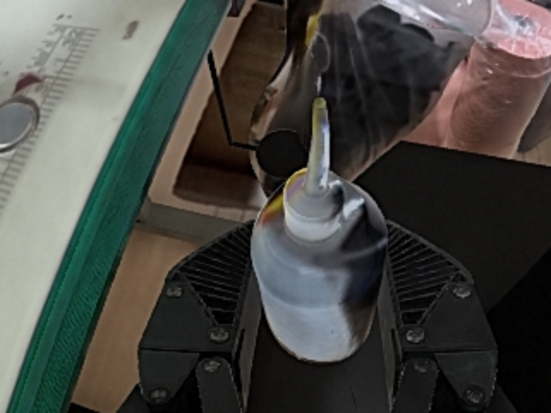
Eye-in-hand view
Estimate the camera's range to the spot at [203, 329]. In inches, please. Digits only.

5.5

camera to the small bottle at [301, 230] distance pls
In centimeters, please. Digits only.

14.3

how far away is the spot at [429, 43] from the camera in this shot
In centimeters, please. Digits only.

34.7

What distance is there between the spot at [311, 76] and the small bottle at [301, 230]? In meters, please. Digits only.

0.290

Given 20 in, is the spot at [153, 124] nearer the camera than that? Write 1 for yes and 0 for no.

1

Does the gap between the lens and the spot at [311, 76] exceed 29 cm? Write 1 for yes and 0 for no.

1

